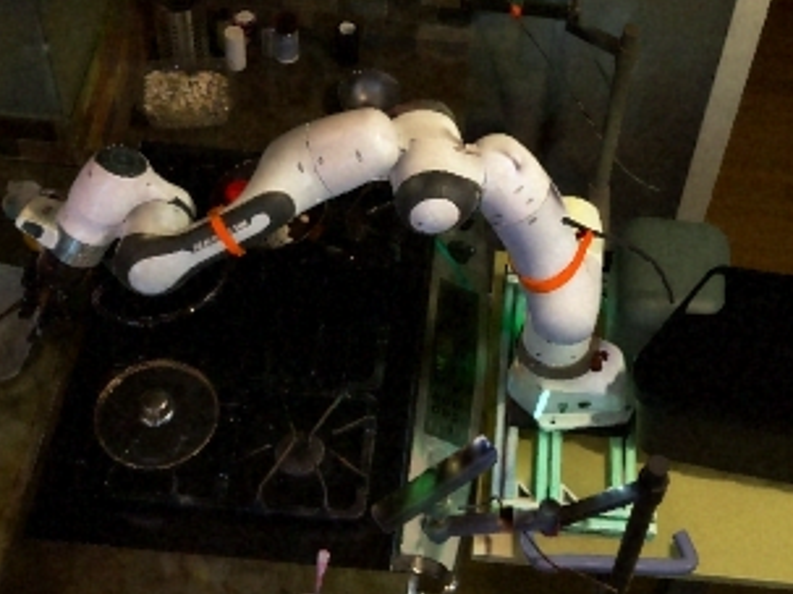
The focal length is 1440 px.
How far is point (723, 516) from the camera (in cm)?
240.5
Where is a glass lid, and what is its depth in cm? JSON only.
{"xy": [140, 419], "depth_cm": 222.3}
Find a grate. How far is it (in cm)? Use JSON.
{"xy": [268, 338], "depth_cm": 240.7}
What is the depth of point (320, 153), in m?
1.96
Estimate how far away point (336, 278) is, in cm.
250.3
